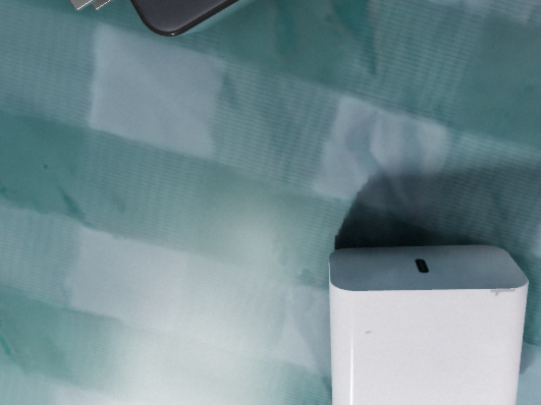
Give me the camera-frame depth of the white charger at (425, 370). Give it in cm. 15.7cm.
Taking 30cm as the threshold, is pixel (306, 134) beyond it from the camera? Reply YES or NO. NO
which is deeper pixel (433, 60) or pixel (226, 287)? Farther: pixel (226, 287)
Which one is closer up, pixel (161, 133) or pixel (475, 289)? Pixel (475, 289) is closest.
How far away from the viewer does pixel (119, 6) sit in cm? Roughly 15.9cm.
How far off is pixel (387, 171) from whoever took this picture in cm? Looks like 16.9cm.
